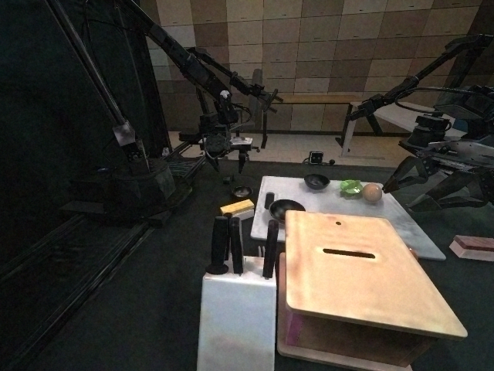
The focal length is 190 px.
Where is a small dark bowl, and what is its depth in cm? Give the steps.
Location: (243, 192)
Edge pixels: (232, 192), (252, 192)
Span in the image = 252 - 232 = 20 px
Real span ≈ 5.8 cm
Distance = focal length · real span / span in the image = 190 · 5.8 / 20 = 55.1 cm
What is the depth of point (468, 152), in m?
0.28
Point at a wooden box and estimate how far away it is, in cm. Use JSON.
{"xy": [353, 318], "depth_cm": 16.7}
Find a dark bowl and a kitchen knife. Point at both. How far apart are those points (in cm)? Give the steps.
Dark bowl: pixel (323, 182), depth ≈ 55.6 cm
Kitchen knife: pixel (235, 236), depth ≈ 18.4 cm
Gap in the image plane ≈ 24.5 cm
Depth gap = 55.6 - 18.4 = 37.2 cm
Straight-line distance = √(gap in the image plane² + depth gap²) = √(24.5² + 37.2²) = 44.5 cm
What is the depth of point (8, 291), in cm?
30.8
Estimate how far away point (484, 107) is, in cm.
24.8
